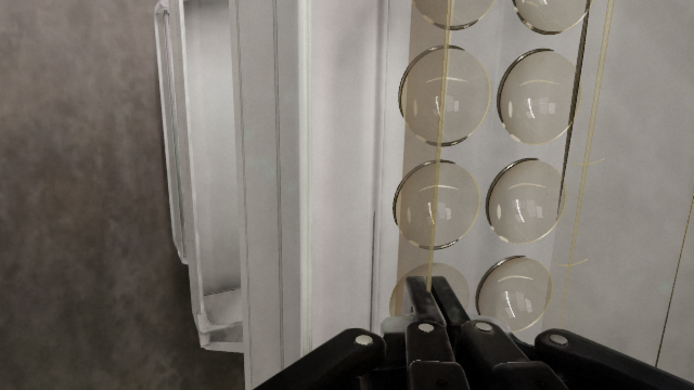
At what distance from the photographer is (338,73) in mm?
227

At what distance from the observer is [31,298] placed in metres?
0.954

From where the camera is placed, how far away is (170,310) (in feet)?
3.601

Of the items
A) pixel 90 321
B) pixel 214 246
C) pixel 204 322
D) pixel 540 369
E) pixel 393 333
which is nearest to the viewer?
pixel 540 369

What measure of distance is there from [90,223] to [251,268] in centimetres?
93.0

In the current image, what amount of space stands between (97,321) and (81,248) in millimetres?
182

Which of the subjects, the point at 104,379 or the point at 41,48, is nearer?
the point at 41,48

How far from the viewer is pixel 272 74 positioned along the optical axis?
15.0cm

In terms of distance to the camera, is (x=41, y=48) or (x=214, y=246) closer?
(x=214, y=246)

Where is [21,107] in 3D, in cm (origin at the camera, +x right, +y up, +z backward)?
(-64.7, 17.3, -87.1)

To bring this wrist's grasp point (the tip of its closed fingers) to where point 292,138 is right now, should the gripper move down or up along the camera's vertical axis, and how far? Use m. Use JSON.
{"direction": "up", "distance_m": 0.058}

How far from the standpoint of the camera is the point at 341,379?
10.4 centimetres

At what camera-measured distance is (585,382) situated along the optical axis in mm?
120

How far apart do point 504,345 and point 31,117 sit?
1.042 metres

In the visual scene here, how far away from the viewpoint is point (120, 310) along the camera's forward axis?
1.043 m

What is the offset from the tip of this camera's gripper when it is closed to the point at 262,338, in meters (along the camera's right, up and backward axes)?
(-0.066, -0.024, -0.028)

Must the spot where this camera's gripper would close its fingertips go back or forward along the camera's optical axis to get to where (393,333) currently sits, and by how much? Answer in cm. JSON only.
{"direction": "back", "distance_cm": 3.8}

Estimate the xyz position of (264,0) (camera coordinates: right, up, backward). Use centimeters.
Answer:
(-2.9, 6.7, -15.1)

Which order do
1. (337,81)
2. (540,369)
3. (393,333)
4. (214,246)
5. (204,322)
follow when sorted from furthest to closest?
(214,246)
(204,322)
(337,81)
(393,333)
(540,369)

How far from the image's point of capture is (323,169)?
0.235 metres

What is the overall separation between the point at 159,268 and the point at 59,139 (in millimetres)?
361

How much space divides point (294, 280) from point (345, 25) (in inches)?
5.41

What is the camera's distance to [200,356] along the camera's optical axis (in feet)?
3.808

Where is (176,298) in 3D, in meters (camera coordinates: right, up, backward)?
(-0.427, -0.259, -1.097)

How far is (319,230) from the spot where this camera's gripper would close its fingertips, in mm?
88

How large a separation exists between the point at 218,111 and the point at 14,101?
614mm

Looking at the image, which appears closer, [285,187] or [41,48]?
[285,187]
